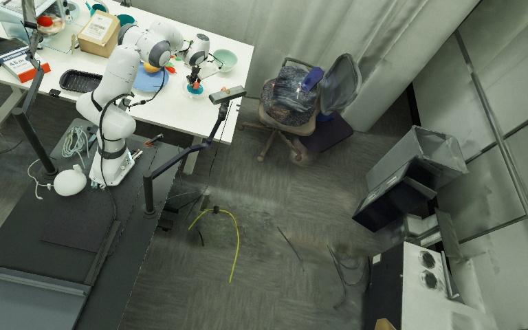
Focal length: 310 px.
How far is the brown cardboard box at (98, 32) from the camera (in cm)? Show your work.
Physical span ≈ 28.1 cm
Endpoints: (91, 54), (105, 12)
Span in pixels = sqrt((105 - 91)^2 + (54 - 12)^2) = 44 px
Depth = focal length * physical span / span in pixels = 310 * 28.1 / 44 = 198.0 cm
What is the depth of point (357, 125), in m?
3.18
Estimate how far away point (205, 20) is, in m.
2.46
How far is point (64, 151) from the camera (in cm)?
150.0
